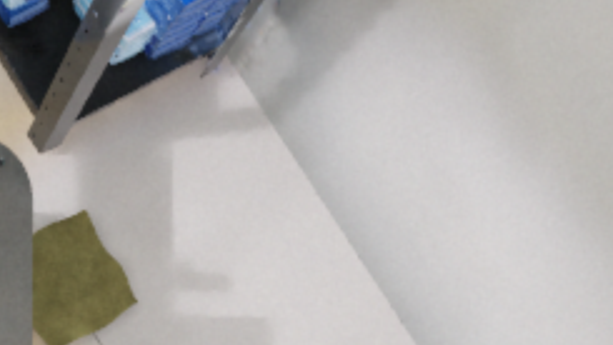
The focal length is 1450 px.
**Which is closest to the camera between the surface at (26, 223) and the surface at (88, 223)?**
The surface at (26, 223) is nearer the lens.

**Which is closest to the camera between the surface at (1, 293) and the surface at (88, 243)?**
The surface at (1, 293) is nearer the lens.

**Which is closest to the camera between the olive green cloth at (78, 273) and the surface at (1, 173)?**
The surface at (1, 173) is nearer the lens.

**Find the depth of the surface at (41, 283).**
1.89 metres or so.

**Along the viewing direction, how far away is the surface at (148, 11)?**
Maybe 1.90 metres.

